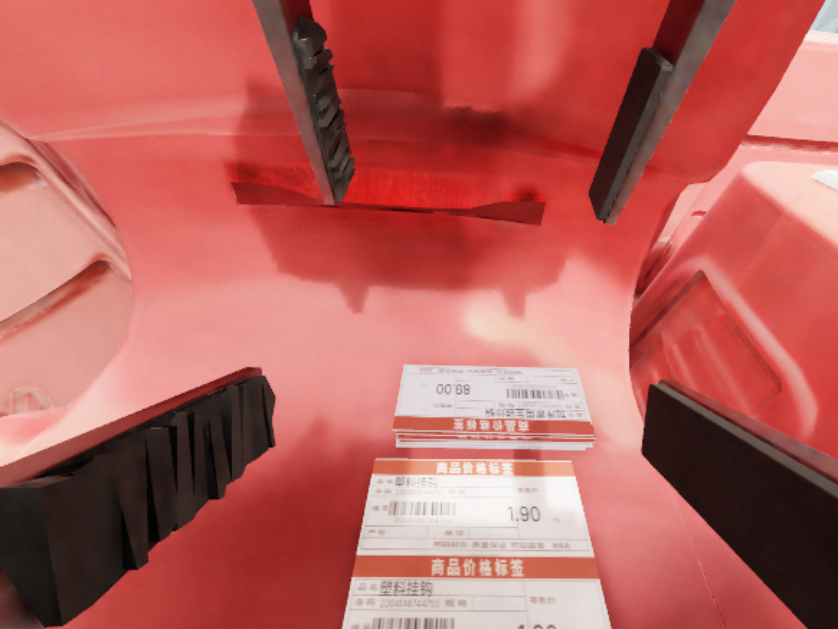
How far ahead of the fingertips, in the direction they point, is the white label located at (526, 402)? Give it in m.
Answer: 0.078 m.
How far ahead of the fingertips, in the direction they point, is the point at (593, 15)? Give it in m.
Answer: 0.083 m.
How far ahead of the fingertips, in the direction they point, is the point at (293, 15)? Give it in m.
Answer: 0.018 m.
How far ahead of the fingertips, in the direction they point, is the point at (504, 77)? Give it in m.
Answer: 0.110 m.
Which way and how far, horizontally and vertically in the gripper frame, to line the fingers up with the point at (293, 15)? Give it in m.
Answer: Left: 0.043 m and up: 0.102 m.
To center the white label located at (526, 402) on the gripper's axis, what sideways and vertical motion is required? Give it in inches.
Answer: Right: 1.3 in and down: 1.1 in.
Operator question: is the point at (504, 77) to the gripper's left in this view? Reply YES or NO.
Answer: NO.
